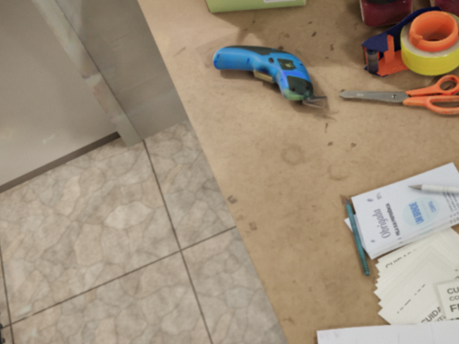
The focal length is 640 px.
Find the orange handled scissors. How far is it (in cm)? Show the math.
Pixel: (438, 95)
Endpoints: (339, 94), (454, 94)
Size in the image = 454 - 339 = 115 px
Actual size ~ 18.1 cm
Distance from the camera = focal length * actual size / size in the image = 640 * 18.1 / 115 = 100.7 cm
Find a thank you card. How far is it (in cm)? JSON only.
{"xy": [386, 204], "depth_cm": 92.0}
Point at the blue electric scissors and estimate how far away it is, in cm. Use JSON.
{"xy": [254, 56], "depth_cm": 108.3}
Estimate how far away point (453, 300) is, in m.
0.83
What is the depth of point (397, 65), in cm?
105.5
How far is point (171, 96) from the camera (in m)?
2.25
